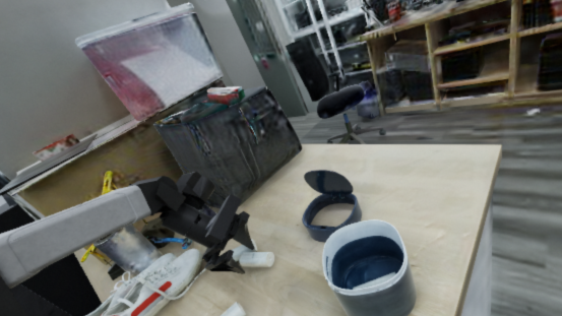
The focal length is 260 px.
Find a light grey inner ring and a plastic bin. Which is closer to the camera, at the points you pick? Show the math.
Light grey inner ring: at (328, 249), depth ≈ 46.4 cm
Plastic bin: at (151, 50), depth ≈ 98.1 cm
Compare the depths: 46.4 < 98.1
Closer: light grey inner ring
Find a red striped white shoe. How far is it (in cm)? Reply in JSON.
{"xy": [140, 298], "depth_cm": 59.8}
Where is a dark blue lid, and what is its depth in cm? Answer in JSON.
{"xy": [328, 181], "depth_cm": 61.9}
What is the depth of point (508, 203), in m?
1.52
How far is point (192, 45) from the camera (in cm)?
108.8
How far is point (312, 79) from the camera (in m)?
2.25
